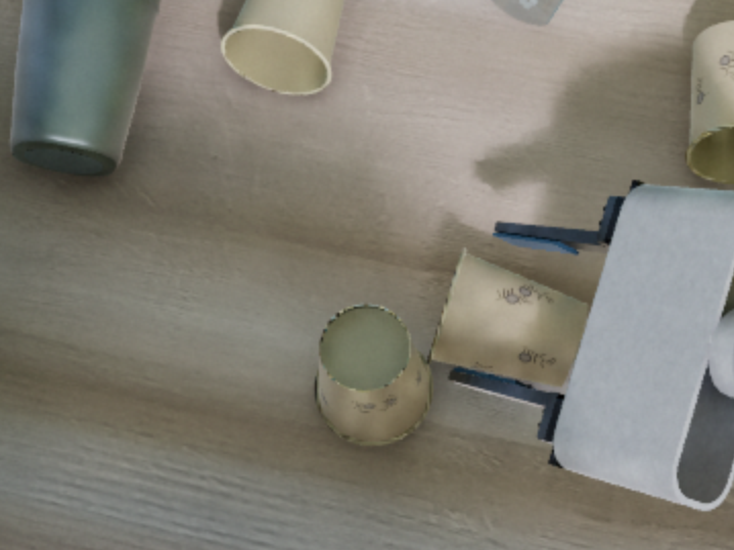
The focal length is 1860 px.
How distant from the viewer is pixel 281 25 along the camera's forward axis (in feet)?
3.80

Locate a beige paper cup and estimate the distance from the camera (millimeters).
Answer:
(516, 311), 1091 millimeters

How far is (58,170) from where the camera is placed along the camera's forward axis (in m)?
1.20

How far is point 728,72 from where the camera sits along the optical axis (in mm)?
1136

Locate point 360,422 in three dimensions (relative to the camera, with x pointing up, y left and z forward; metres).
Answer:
(-0.087, 0.004, 1.103)

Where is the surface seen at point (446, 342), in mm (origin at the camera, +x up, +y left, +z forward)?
(-40, -47, 1095)

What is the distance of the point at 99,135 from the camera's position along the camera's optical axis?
114.8 centimetres

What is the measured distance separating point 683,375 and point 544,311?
180 millimetres

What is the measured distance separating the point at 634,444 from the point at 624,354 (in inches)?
1.99

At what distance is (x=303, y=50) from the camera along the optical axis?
4.015 feet

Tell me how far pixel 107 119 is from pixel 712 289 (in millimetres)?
415

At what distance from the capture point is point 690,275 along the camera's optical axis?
37.05 inches

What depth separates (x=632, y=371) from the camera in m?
0.95

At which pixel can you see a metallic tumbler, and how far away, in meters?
(66, 39), 1.149 meters

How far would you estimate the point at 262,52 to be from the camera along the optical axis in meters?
1.22

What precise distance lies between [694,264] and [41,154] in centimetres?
43.6
